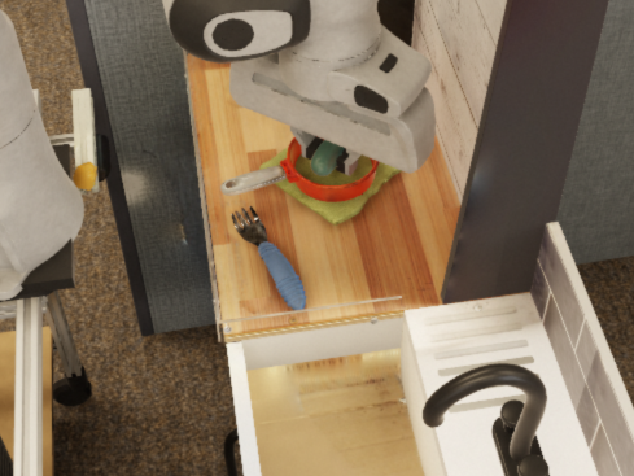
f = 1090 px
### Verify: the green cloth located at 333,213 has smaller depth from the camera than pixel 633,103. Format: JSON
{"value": true}

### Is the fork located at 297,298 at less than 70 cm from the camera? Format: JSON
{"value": false}

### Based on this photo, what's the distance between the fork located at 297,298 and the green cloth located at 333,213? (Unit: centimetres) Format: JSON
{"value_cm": 10.8}

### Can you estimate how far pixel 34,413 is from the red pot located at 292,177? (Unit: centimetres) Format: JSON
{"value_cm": 32.0}

